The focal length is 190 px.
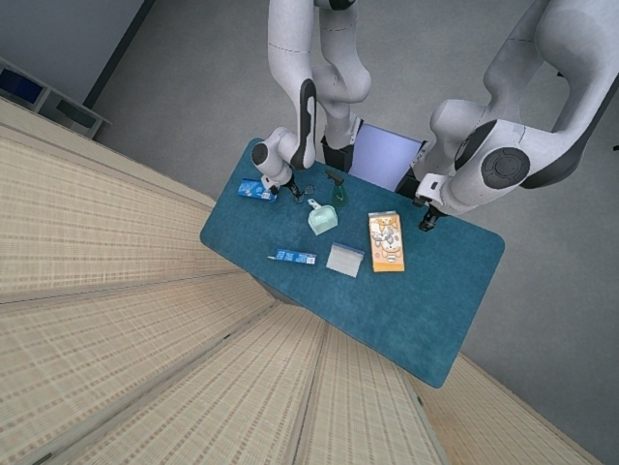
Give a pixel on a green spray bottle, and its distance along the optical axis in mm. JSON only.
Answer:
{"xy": [342, 201], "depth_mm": 898}

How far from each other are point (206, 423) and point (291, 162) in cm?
76.6

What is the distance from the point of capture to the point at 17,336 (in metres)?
0.468

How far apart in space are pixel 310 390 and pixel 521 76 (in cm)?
111.8

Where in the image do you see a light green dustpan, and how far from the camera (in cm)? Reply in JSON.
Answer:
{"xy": [325, 218], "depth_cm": 101.7}

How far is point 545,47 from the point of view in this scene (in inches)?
13.99

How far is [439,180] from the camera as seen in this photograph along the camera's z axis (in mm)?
477

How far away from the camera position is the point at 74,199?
670mm

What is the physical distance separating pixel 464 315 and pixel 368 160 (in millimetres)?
1105

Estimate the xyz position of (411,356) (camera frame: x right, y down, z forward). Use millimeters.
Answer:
(465, 562, 863)

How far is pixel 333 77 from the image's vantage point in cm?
69.2

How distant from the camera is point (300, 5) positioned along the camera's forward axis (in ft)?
1.312

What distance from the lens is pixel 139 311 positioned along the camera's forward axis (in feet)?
2.417

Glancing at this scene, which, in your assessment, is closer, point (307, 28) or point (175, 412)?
point (307, 28)

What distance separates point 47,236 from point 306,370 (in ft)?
3.229

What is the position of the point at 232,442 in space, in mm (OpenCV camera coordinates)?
(-180, 491, 445)

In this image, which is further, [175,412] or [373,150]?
[373,150]

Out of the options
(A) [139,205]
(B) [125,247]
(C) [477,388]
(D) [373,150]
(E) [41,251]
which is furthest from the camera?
(D) [373,150]

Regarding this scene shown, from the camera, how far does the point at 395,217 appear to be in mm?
890
